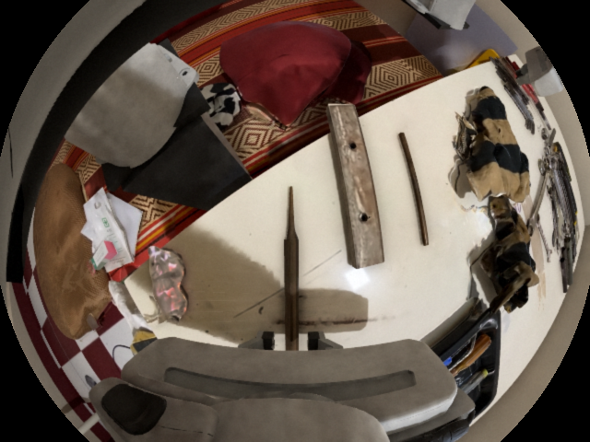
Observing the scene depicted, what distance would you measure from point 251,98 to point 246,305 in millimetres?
517

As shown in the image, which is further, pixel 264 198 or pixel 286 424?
pixel 264 198

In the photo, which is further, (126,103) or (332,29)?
(332,29)

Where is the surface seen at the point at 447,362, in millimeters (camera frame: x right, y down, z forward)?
(182, 169, 159)

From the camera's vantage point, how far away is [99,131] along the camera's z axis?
0.394 ft

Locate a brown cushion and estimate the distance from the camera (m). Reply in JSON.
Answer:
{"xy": [88, 296], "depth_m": 0.424}

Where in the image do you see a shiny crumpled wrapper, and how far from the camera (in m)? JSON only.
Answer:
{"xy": [171, 298], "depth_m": 0.183}

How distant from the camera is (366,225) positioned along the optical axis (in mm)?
182

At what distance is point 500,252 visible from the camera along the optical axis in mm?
166

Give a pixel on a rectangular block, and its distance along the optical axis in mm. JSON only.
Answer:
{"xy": [351, 180], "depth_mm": 184}

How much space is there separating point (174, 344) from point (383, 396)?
13.5cm

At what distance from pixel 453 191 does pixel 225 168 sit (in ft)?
1.185

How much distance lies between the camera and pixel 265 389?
8.4cm

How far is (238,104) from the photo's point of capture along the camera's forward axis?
0.528m

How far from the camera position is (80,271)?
18.15 inches

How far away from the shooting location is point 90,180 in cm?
53.1

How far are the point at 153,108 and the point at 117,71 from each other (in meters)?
0.062

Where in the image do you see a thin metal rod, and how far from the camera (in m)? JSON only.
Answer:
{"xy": [402, 135], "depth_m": 0.196}

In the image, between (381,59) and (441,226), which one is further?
(381,59)

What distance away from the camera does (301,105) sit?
48.2 centimetres

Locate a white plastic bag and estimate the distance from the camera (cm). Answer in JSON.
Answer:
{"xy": [100, 231], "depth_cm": 49.6}

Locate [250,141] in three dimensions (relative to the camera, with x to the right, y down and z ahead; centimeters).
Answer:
(-12.7, -22.6, 55.1)
